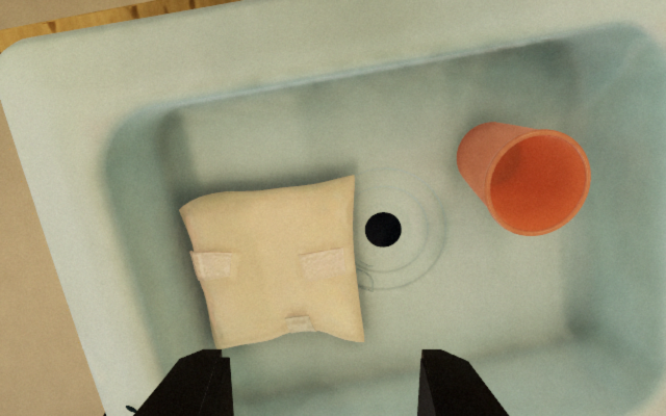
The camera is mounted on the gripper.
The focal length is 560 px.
i need the depth for the cloth pouch at (283, 278)
A: 54 centimetres
B: 25 centimetres
-> B
Which is nearest the camera out of the point at (200, 44) and the orange-red cup at (545, 164)?
A: the point at (200, 44)
B: the orange-red cup at (545, 164)
-> A
How much larger is the depth of the point at (361, 334) than that of the point at (76, 249)?
A: 4 centimetres
B: 15 centimetres
C: 7 centimetres
D: 31 centimetres
-> C
